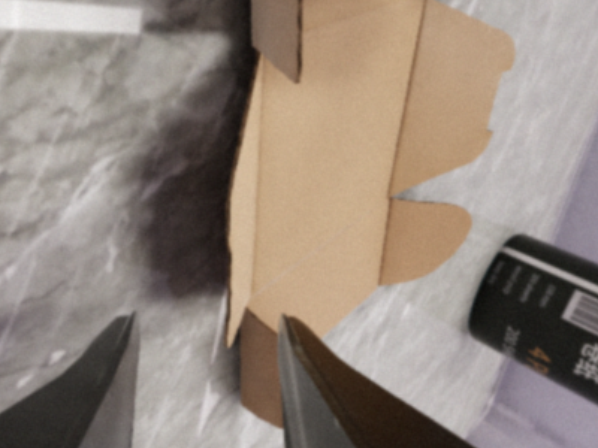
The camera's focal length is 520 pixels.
Along the camera's depth axis, how much farther is point (283, 88) than point (392, 403)? Spell it out.
=> Three inches.
Distance from point (283, 88) to point (468, 369)? Spell it out.
=> Nineteen inches.
Where along the depth axis is point (74, 396), counting from the camera? Spell it out.
=> Three inches.
Depth reading at point (305, 354)? Spell it out.
=> Four inches.
Estimate depth: point (498, 212). Spell it out.
=> Eighteen inches.
Depth estimate for point (59, 67), please. Spell it out.
=> Four inches.
Given 15 inches, is point (468, 369) nearer the camera than that? Write 1 for yes and 0 for no.
=> 0
